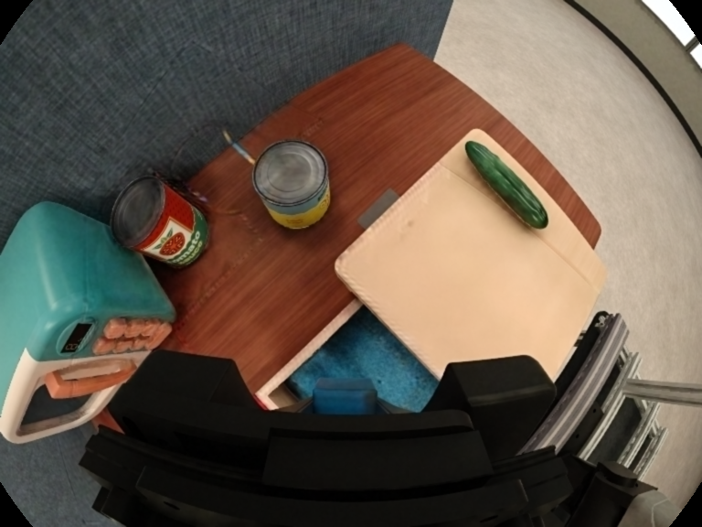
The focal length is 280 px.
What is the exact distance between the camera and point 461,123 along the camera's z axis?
11.90 inches

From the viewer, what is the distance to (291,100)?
30.1 cm

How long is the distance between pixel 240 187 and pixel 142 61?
0.164 m

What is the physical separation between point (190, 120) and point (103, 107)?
94mm

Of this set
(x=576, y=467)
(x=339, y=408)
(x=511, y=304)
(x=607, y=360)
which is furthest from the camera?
(x=607, y=360)

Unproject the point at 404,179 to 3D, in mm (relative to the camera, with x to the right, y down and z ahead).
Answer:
(55, -87, 283)

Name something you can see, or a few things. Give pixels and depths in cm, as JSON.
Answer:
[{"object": "green cucumber", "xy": [485, 164], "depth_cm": 15.4}]

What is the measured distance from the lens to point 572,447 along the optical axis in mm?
221

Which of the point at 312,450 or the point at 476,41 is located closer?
the point at 312,450

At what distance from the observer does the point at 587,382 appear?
231 millimetres

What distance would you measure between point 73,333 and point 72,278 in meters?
0.035

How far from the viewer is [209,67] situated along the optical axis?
0.188 meters

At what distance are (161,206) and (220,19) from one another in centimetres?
16.2

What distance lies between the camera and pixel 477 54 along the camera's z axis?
1.223 metres

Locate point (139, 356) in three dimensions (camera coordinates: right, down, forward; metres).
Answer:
(-0.207, 0.091, 0.214)

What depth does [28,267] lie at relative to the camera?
0.099 metres

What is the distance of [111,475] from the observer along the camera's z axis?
0.024m

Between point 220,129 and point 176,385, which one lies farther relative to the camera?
point 220,129
